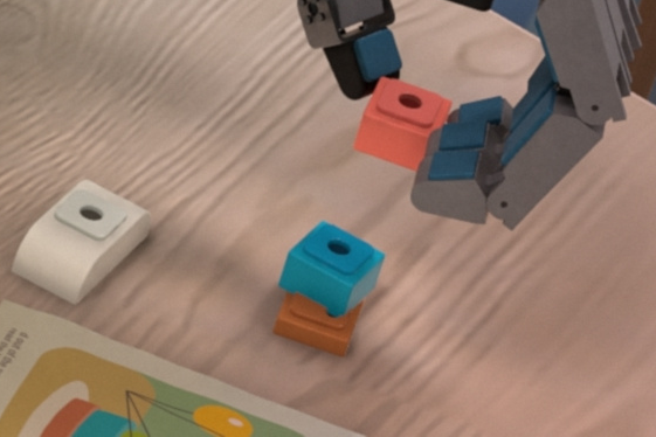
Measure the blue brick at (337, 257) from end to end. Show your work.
Real size ≈ 3.4 cm
Edges: (314, 301), (351, 233)
Size in pixels = sqrt((351 - 314)^2 + (301 - 233)^2) = 77 px
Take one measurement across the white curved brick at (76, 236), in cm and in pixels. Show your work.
Real size ≈ 3.6 cm
Edges: (49, 209), (110, 270)
Size in pixels = sqrt((110 - 49)^2 + (270 - 209)^2) = 86 px
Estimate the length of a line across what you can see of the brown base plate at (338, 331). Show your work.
Real size ≈ 3.2 cm
Edges: (281, 302), (354, 327)
Size in pixels = sqrt((354 - 281)^2 + (327 - 302)^2) = 77 px
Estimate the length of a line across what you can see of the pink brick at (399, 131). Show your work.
Real size ≈ 3.4 cm
Edges: (389, 160), (415, 86)
Size in pixels = sqrt((415 - 389)^2 + (160 - 86)^2) = 78 px
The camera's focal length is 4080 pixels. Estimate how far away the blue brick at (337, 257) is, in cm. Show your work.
Depth = focal length * real size / size in pixels = 4080 * 3.4 / 77 = 180.2 cm
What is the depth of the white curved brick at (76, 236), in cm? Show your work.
Depth = focal length * real size / size in pixels = 4080 * 3.6 / 86 = 170.8 cm
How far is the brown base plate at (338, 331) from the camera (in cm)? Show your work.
Depth = focal length * real size / size in pixels = 4080 * 3.2 / 77 = 169.6 cm
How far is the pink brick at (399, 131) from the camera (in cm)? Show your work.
Depth = focal length * real size / size in pixels = 4080 * 3.4 / 78 = 177.8 cm
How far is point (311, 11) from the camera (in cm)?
170.9
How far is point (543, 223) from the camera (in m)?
1.827
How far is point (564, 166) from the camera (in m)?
1.610
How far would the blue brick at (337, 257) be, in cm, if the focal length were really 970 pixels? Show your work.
Depth = focal length * real size / size in pixels = 970 * 3.4 / 77 = 42.8 cm
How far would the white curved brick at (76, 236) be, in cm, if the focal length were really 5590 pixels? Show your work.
Depth = focal length * real size / size in pixels = 5590 * 3.6 / 86 = 234.0 cm
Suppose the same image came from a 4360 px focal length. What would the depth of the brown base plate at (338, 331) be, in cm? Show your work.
Depth = focal length * real size / size in pixels = 4360 * 3.2 / 77 = 181.2 cm
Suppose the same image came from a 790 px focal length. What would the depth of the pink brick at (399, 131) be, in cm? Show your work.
Depth = focal length * real size / size in pixels = 790 * 3.4 / 78 = 34.4 cm
